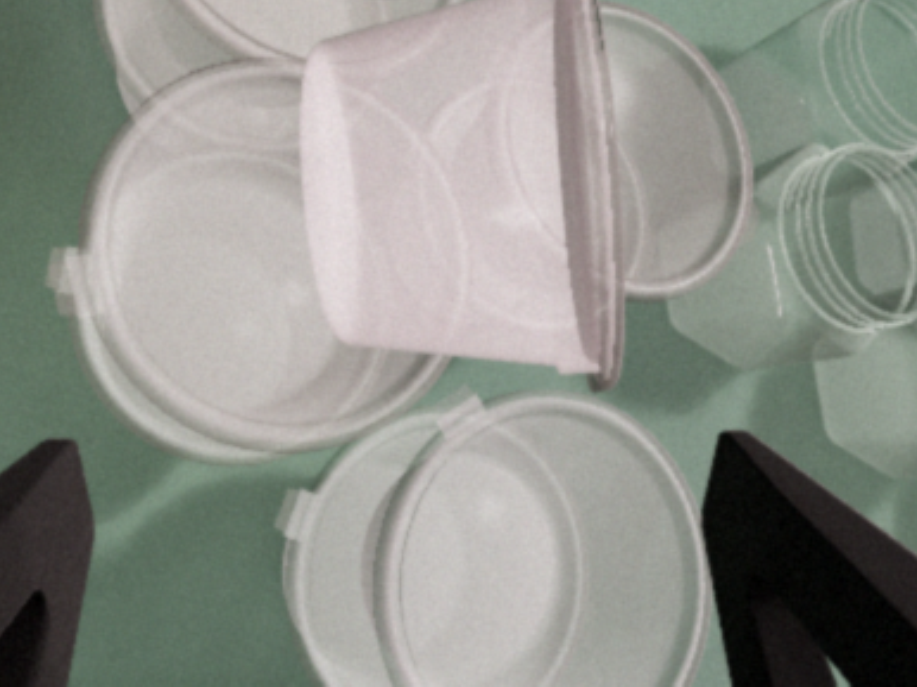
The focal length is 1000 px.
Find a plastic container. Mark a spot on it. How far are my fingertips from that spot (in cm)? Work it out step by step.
Where the fingertips would meet: at (404, 477), depth ≈ 10.8 cm
Plastic container: at (483, 186), depth ≈ 13.9 cm
Forward = object depth − fingertip depth = 13.9 − 10.8 = 3.1 cm
Right of the fingertips ≈ 0.9 cm
Down from the fingertips ≈ -3.3 cm
Total distance = √(forward² + right² + down²) = √(3.1² + 0.9² + (-3.3)²) = 4.6 cm
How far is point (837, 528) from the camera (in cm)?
8.4
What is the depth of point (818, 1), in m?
0.402
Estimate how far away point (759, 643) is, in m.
0.097
